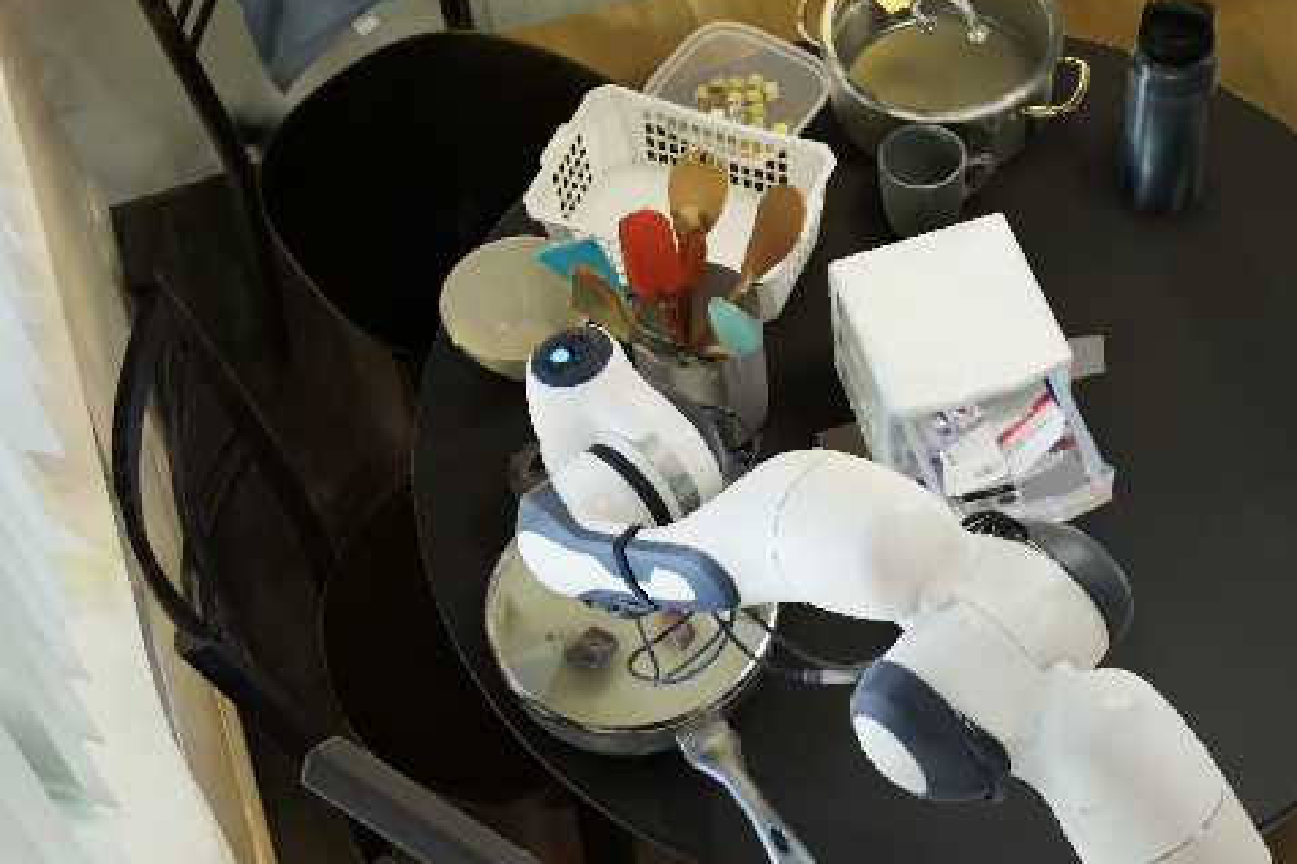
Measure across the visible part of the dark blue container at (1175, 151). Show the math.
True span ~ 8.3 cm
Edge pixels: (1125, 128), (1206, 138)
Span in the image = sqrt((1206 - 1125)**2 + (138 - 128)**2) = 82 px
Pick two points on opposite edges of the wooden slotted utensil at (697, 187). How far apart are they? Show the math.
True span ~ 7.7 cm
Edge pixels: (697, 149), (697, 225)
Span in the image = 225 - 149 = 76 px
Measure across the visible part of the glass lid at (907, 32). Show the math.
True span ~ 25.4 cm
Edge pixels: (820, 32), (1061, 32)
Span in the image = 1061 - 820 = 241 px
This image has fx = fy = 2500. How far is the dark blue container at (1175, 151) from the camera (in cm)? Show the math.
Distance from the camera = focal length * true span / span in the image = 2500 * 8.3 / 82 = 253.0 cm
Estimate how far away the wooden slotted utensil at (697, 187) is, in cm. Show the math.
Distance from the camera = focal length * true span / span in the image = 2500 * 7.7 / 76 = 253.3 cm
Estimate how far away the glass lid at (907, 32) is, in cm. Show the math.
Distance from the camera = focal length * true span / span in the image = 2500 * 25.4 / 241 = 263.5 cm
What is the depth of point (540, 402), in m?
1.998
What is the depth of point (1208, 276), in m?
2.567
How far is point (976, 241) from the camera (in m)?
2.409
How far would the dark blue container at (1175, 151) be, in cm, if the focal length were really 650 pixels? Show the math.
Distance from the camera = focal length * true span / span in the image = 650 * 8.3 / 82 = 65.8 cm
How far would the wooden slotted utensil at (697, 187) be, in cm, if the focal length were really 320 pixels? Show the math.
Distance from the camera = focal length * true span / span in the image = 320 * 7.7 / 76 = 32.4 cm
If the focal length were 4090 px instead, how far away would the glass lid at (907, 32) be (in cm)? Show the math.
Distance from the camera = focal length * true span / span in the image = 4090 * 25.4 / 241 = 431.1 cm
